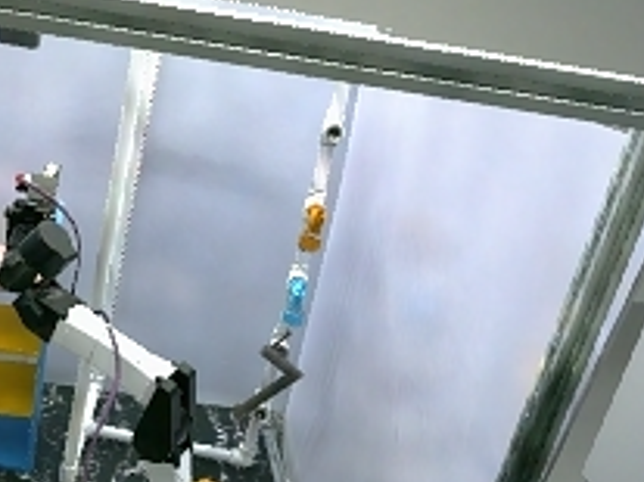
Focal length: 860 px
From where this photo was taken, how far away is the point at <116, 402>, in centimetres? 195.9 centimeters.
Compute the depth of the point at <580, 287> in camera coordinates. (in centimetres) 92.0 centimeters.
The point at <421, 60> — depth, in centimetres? 77.5 centimeters.
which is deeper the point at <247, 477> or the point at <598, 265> The point at <247, 477>.
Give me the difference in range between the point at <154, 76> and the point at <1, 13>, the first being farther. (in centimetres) 104.2 centimeters.
